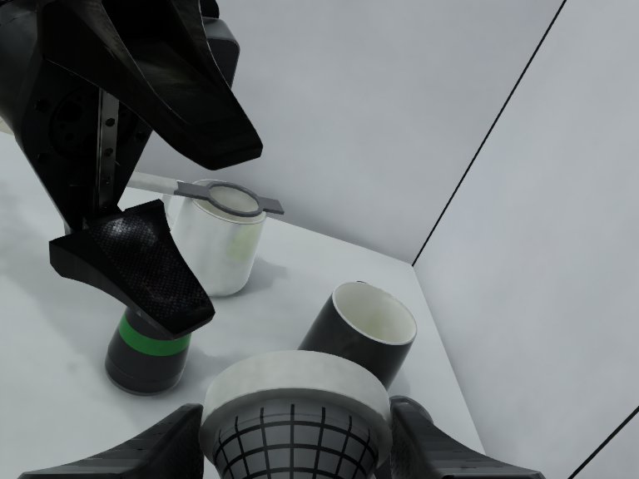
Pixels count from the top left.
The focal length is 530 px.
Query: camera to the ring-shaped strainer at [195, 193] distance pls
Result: 51.0 centimeters
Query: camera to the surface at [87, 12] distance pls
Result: 16.2 centimeters
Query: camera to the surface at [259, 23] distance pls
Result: 62.3 centimeters
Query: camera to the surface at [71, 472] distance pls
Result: 10.6 centimeters
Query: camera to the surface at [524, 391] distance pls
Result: 48.4 centimeters
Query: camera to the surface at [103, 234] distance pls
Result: 23.8 centimeters
